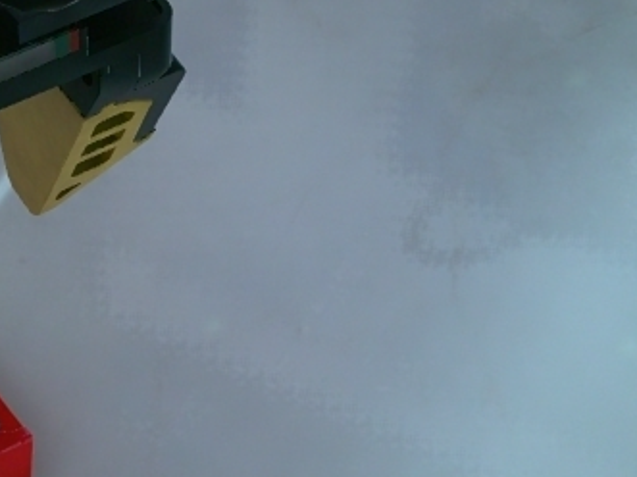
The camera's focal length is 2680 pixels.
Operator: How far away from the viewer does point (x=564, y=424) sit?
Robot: About 0.697 meters.
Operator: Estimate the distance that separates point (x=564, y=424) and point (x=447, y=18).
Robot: About 0.153 meters.
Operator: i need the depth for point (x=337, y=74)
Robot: About 0.775 meters.
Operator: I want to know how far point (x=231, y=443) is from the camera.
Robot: About 0.681 meters.
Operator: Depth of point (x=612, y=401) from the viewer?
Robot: About 0.704 meters.
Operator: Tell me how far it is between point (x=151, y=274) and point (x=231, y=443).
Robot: About 0.060 meters.
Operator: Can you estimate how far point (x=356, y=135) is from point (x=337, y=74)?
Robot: About 0.025 meters.
